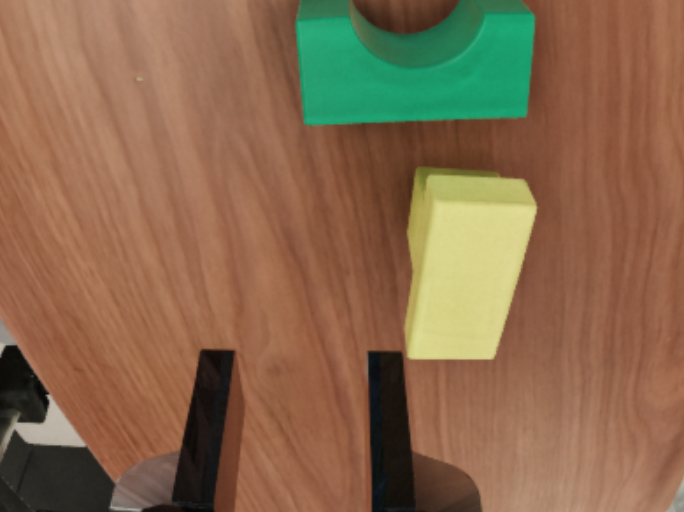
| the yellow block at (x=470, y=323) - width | 1.2 inches |
